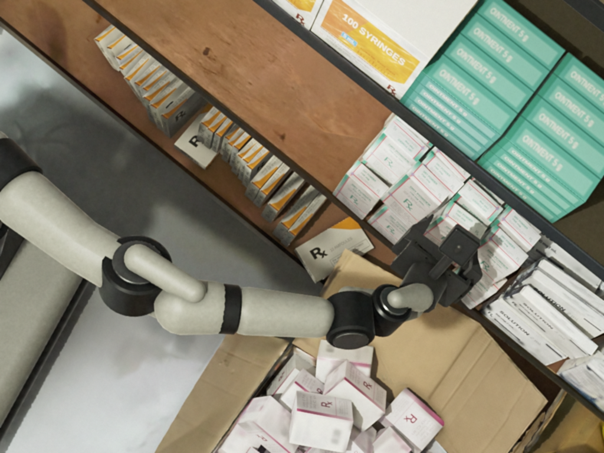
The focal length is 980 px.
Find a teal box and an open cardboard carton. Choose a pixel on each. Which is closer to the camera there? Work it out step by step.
Teal box: at (493, 33), depth ~ 124.6 cm
Open cardboard carton: at (249, 368), depth ~ 197.2 cm
Comparison: 124.6 < 197.2
Closer to the camera: teal box
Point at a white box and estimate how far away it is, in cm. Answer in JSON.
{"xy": [393, 163], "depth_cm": 149.7}
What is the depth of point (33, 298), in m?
1.998
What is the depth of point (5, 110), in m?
2.316
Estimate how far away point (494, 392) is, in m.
1.845
